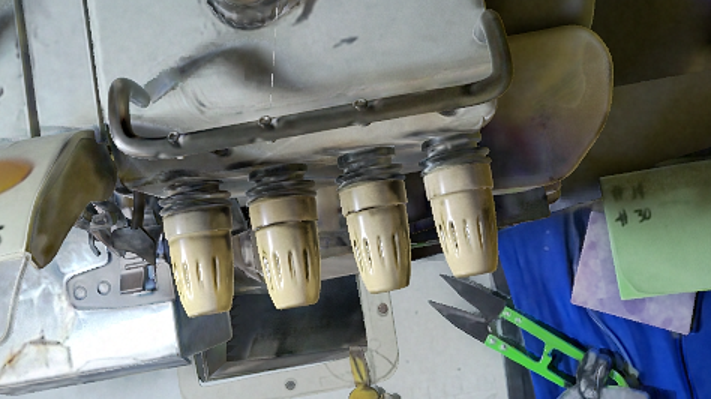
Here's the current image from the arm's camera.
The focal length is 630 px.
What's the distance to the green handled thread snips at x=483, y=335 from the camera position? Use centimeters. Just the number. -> 36.4
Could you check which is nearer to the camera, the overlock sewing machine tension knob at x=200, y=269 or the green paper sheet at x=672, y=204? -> overlock sewing machine tension knob
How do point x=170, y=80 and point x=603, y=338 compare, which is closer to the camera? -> point x=170, y=80
